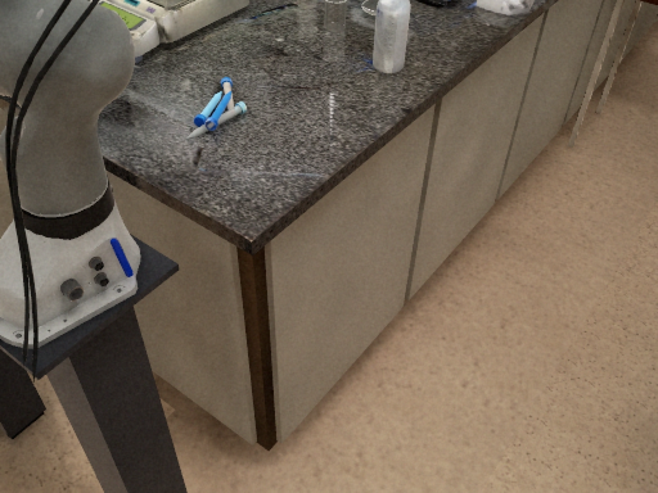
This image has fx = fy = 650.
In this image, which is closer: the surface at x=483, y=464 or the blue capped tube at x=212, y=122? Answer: blue capped tube at x=212, y=122
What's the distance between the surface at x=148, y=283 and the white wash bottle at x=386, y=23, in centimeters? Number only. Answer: 71
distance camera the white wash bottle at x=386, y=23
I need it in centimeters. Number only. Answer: 127
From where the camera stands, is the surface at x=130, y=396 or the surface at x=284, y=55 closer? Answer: surface at x=130, y=396
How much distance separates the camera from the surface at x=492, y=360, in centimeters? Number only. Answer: 199
